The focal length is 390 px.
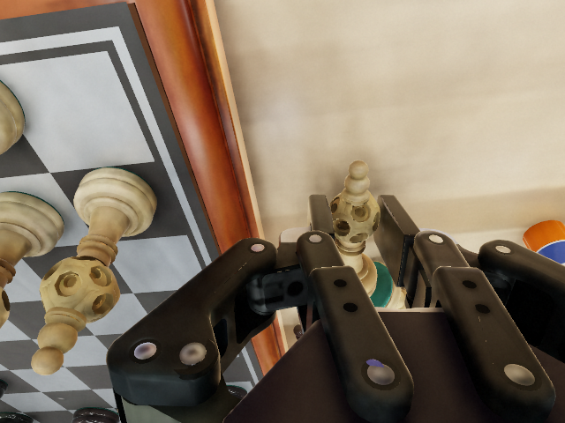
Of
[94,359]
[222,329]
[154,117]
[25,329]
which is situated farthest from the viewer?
[94,359]

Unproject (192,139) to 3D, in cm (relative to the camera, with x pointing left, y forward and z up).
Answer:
(3.1, 13.3, 2.5)

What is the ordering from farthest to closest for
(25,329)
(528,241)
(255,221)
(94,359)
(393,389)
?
(94,359) → (25,329) → (528,241) → (255,221) → (393,389)

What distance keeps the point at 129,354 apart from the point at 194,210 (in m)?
0.082

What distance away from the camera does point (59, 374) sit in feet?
0.874

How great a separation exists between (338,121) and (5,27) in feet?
0.357

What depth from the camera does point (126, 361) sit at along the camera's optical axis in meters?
0.077

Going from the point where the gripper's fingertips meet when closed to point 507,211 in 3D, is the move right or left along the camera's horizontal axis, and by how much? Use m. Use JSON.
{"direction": "right", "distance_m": 0.078}

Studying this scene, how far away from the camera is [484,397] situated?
0.236 ft

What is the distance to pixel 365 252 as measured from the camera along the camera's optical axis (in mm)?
209

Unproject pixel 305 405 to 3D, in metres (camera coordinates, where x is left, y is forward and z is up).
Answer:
(-0.004, 0.072, -0.036)

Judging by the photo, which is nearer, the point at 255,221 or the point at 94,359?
the point at 255,221

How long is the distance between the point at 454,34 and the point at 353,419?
0.395 feet

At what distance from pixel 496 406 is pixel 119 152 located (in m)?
0.127

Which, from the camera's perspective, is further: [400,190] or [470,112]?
[400,190]

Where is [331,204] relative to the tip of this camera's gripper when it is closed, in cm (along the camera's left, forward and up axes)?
(0.9, -0.8, 0.5)

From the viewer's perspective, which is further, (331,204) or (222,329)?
(331,204)

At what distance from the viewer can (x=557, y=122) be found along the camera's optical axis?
0.154m

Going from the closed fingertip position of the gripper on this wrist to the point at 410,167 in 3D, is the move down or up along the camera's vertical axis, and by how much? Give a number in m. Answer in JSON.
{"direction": "up", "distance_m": 0.021}

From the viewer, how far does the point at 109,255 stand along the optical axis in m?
0.127

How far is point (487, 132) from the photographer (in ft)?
0.515

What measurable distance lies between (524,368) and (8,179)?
6.55 inches

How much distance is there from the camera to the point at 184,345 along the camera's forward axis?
8.2 centimetres

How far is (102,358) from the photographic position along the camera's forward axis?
9.79 inches

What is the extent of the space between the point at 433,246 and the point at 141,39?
10.4cm

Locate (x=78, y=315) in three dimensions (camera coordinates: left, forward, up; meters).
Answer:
(0.057, 0.109, -0.029)

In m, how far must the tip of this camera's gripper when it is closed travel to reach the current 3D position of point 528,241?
0.097
